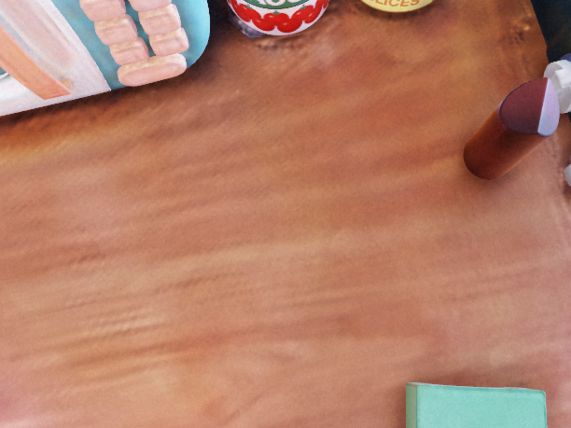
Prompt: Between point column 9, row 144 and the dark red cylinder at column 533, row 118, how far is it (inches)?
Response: 11.2 inches

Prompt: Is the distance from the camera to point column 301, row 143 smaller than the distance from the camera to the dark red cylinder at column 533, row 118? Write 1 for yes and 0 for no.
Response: 0

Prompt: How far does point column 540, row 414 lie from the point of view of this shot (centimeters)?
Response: 29.8 centimeters

